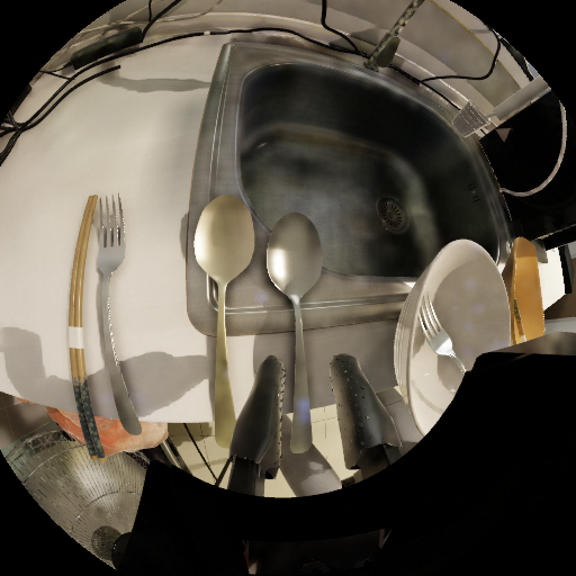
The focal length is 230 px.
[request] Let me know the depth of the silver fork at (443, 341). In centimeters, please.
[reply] about 17.5 centimeters
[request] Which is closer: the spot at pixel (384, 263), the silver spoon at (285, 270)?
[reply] the silver spoon at (285, 270)
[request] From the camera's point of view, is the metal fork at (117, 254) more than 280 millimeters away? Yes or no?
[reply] no
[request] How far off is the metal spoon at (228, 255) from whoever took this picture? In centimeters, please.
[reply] about 16.3 centimeters
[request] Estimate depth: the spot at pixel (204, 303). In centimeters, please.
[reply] about 15.4 centimeters
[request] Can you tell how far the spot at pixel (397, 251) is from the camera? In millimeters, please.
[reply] about 458 millimeters
